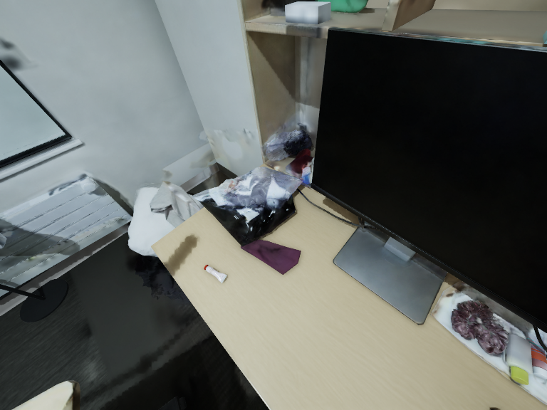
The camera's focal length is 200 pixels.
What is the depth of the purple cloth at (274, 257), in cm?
63.1
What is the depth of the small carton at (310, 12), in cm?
45.5
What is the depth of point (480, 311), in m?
0.478
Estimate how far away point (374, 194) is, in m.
0.431
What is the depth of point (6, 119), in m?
1.005
